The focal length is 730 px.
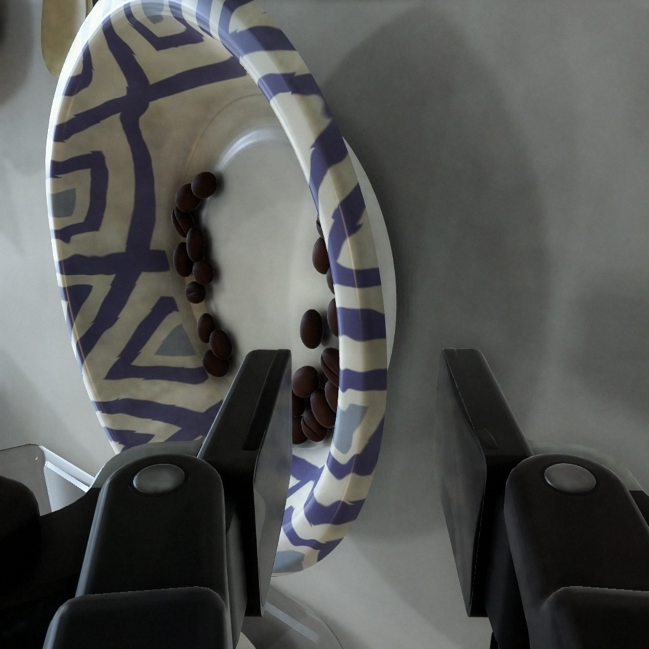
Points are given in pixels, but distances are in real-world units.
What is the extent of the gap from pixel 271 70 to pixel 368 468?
77 millimetres

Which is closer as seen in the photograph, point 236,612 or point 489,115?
point 236,612

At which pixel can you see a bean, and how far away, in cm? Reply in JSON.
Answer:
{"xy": [183, 224], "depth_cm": 22.8}

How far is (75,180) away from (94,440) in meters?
0.17

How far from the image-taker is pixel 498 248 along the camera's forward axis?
14.8 centimetres

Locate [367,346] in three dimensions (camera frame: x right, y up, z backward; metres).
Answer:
(0.008, -0.004, -0.130)

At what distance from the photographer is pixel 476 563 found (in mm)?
84

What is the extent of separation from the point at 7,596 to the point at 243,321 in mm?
161

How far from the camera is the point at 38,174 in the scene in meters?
0.33

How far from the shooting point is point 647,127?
12.0 centimetres

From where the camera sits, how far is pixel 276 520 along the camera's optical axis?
99mm

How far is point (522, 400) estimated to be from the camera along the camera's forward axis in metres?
0.15

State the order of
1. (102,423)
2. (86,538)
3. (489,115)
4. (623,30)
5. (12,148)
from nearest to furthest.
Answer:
(86,538), (623,30), (489,115), (102,423), (12,148)

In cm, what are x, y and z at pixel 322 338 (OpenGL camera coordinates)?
(0.0, -0.4, -19.5)

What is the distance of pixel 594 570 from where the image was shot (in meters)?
0.06

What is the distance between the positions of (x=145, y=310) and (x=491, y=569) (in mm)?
179

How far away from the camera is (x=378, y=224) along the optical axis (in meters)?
0.16

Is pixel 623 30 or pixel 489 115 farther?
pixel 489 115
